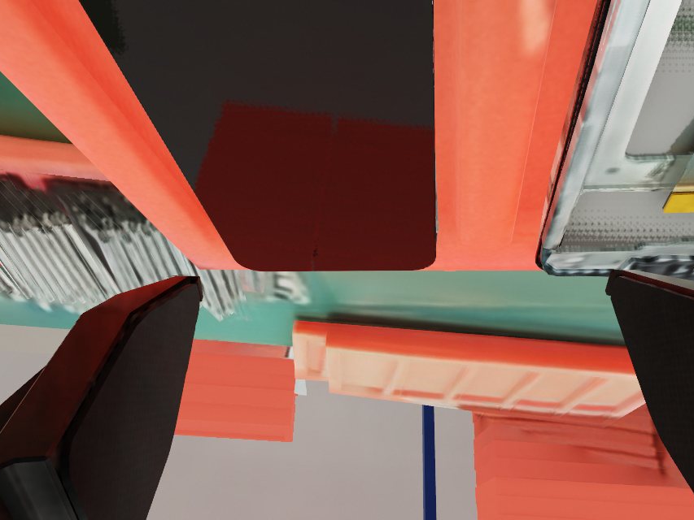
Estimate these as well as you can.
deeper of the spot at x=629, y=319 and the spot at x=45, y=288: The spot at x=45, y=288
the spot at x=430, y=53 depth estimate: 11.7 cm
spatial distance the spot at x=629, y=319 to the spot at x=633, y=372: 77.2 cm
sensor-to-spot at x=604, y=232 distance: 16.2 cm
